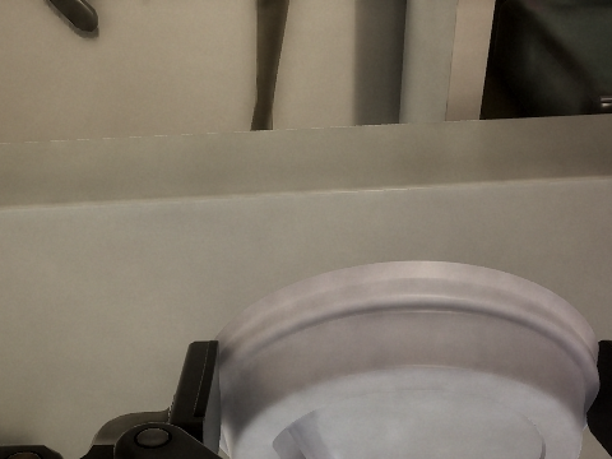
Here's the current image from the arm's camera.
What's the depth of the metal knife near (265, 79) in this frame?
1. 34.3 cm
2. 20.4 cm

1. 34.3 cm

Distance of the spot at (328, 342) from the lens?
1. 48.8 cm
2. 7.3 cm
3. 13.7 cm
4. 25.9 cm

3. 13.7 cm

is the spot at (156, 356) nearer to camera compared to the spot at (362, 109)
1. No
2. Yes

2. Yes

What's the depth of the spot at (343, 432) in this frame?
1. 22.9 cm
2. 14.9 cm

2. 14.9 cm

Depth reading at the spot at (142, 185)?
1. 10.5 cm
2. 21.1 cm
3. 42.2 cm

2. 21.1 cm

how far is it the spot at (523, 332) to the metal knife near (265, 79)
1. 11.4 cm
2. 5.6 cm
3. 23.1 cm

3. 23.1 cm

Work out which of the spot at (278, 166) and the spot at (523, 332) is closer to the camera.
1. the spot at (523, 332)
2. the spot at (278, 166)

1. the spot at (523, 332)

